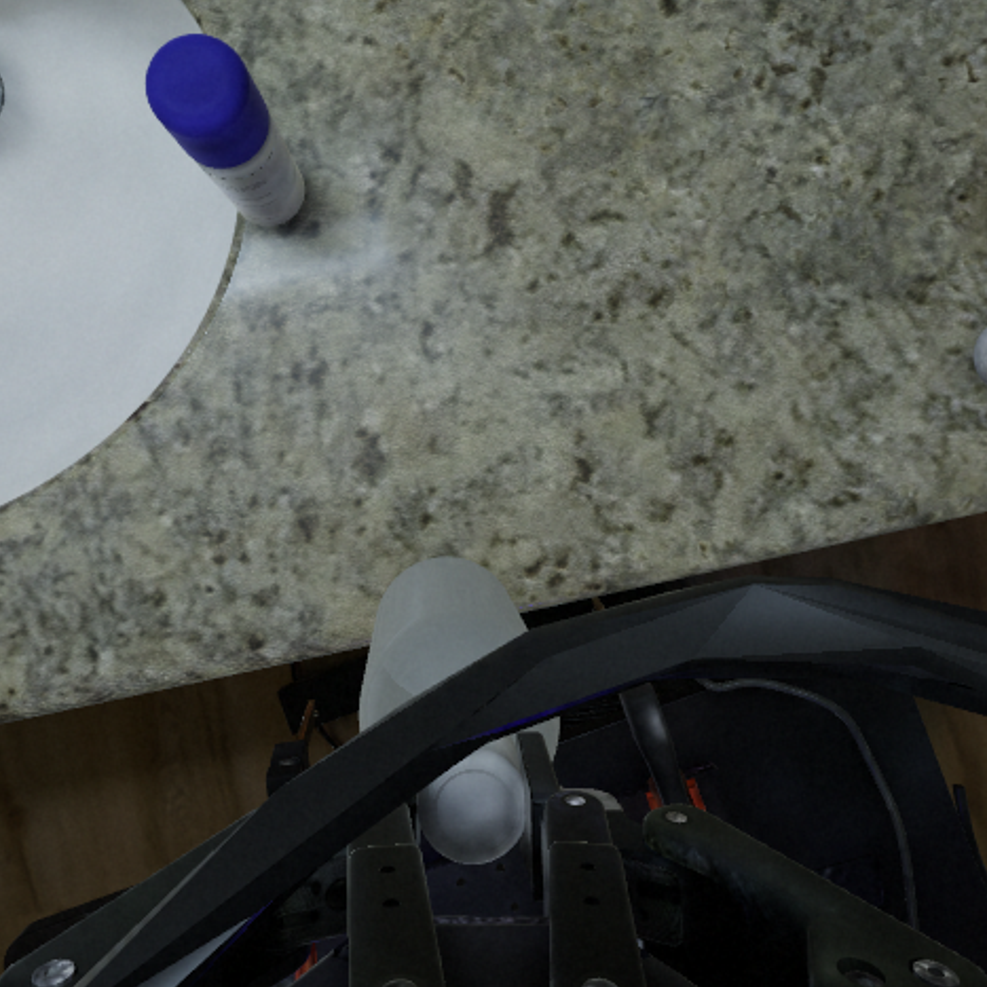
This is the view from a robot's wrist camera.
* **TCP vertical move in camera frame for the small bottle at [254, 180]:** up
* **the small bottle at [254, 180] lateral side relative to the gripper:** left
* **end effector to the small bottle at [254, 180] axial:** 0.11 m
